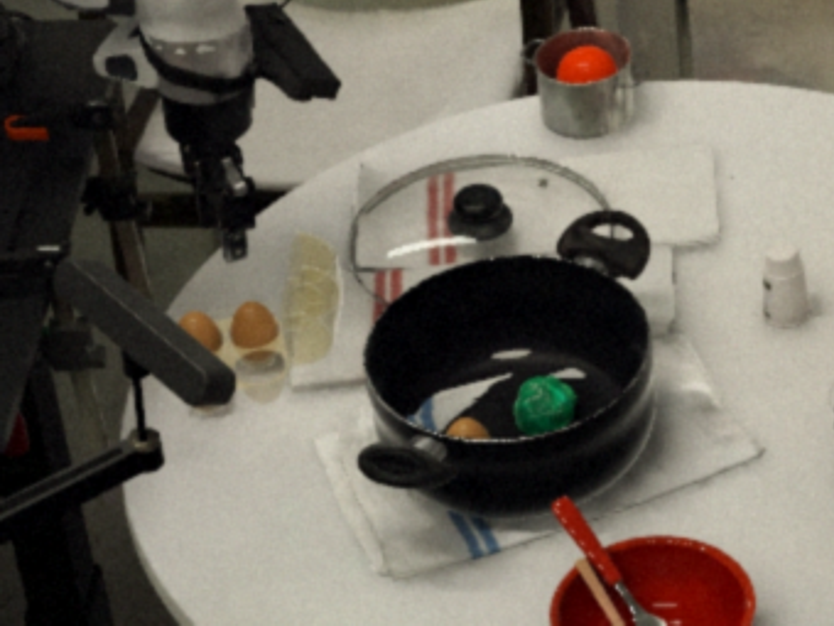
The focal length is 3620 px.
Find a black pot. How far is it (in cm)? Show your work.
Pixel: (455, 347)
Edge pixels: (365, 372), (652, 362)
Span in pixels = sqrt((652 - 365)^2 + (372 - 362)^2) = 287 px
Real span ≈ 25.0 cm
Distance from the camera = focal length * real span / span in pixels = 3620 * 25.0 / 287 = 315.3 cm
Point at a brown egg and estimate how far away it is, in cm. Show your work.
Pixel: (244, 330)
Edge pixels: (230, 325), (277, 325)
Span in pixels = 277 - 230 = 47 px
Real span ≈ 4.1 cm
Distance from the camera = focal length * real span / span in pixels = 3620 * 4.1 / 47 = 315.8 cm
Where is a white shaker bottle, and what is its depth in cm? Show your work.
Pixel: (781, 285)
Edge pixels: (787, 241), (787, 328)
Span in pixels = 328 - 241 = 87 px
Real span ≈ 7.9 cm
Distance from the camera = focal length * real span / span in pixels = 3620 * 7.9 / 87 = 328.7 cm
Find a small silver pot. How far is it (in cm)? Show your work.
Pixel: (572, 109)
Edge pixels: (539, 98), (631, 66)
Span in pixels = sqrt((631 - 539)^2 + (98 - 66)^2) = 97 px
Real span ≈ 9.3 cm
Distance from the camera = focal length * real span / span in pixels = 3620 * 9.3 / 97 = 347.1 cm
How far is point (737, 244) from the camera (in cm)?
327.4
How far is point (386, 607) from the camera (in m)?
2.93
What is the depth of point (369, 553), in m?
2.98
